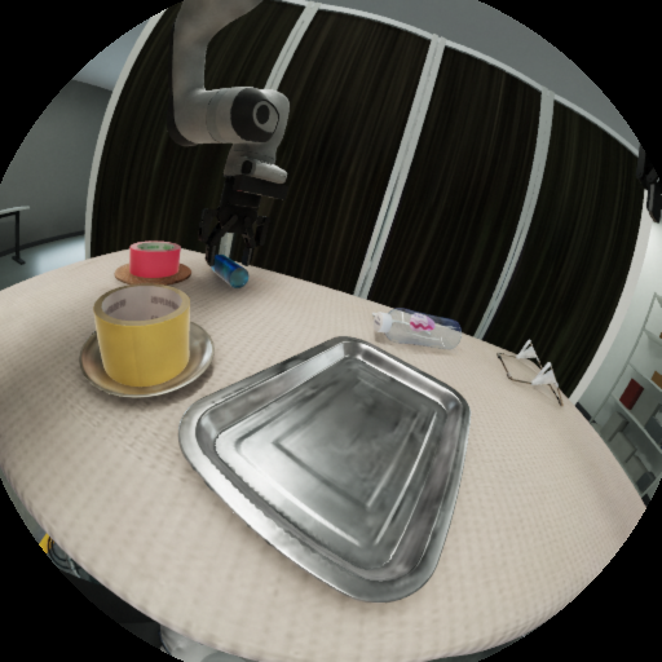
In this image, the depth of the clear plastic bottle at x=446, y=338 is roughly 401 mm.
Of the metal wire rack at x=530, y=351 and the red tape at x=154, y=266, the camera is closer to the red tape.
The z-distance from the camera to the round steel plate at x=203, y=343 is 237 mm.
Measured from the camera, the closer of the yellow tape at x=137, y=325 and the steel tray at x=367, y=458 is the yellow tape.
Checking point x=299, y=513 against the blue bottle at x=226, y=272, the farther from the camera turns out to be the blue bottle at x=226, y=272.
As for point x=429, y=435 and point x=385, y=557, the farther away is point x=429, y=435.
The depth at point x=184, y=91 is 203 mm.
Looking at point x=181, y=429 and point x=435, y=466, the camera sits closer to point x=181, y=429.
